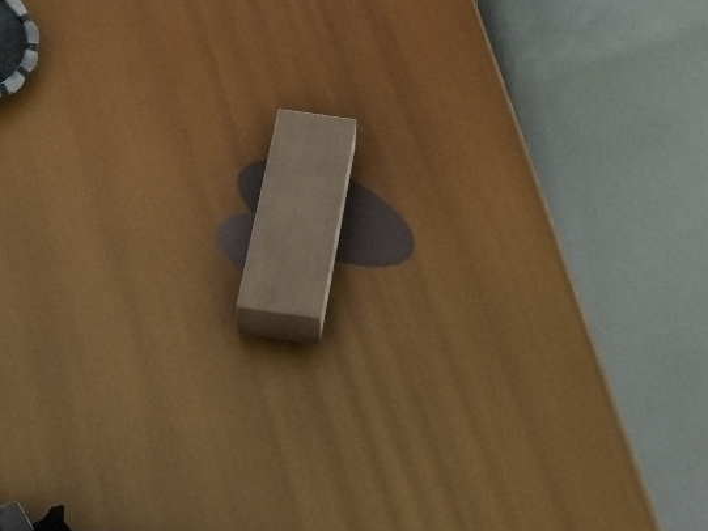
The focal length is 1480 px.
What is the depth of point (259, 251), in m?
0.440
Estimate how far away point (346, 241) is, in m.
0.461
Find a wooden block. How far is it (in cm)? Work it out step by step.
Position in the image: (306, 160)
Edges: (255, 218), (340, 234)
Size in pixels = √((340 - 255)² + (234 - 218)²) = 86 px
Real size ≈ 2.6 cm
Depth = focal length · real size / size in pixels = 1480 · 2.6 / 86 = 44.7 cm
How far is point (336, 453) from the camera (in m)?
0.426
